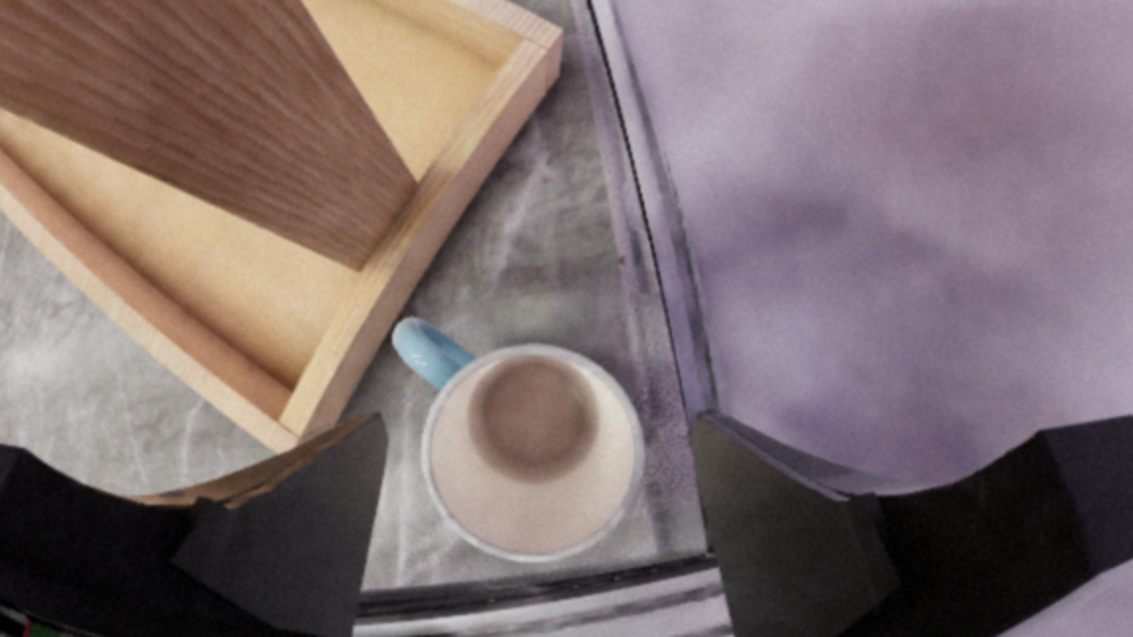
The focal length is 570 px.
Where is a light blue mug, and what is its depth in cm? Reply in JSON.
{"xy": [531, 472], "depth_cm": 28.3}
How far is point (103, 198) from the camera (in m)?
0.269
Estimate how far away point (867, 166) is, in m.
0.132
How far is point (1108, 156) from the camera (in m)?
0.059
